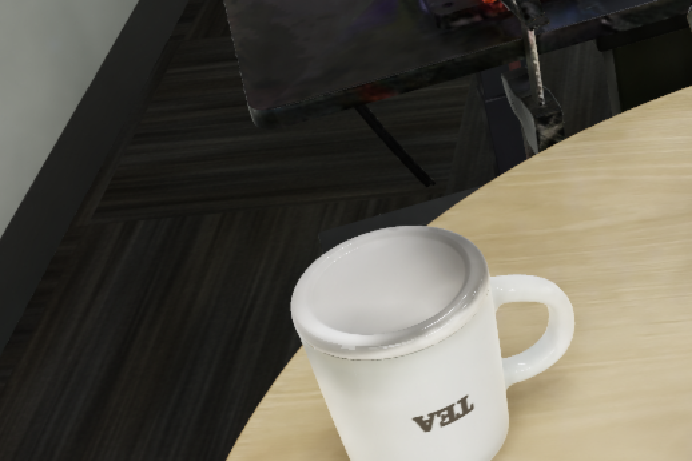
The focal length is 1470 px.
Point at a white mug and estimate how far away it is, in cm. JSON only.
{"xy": [368, 294], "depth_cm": 71.4}
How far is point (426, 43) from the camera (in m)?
1.025
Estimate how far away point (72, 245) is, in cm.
240.1
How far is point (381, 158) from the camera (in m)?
2.434
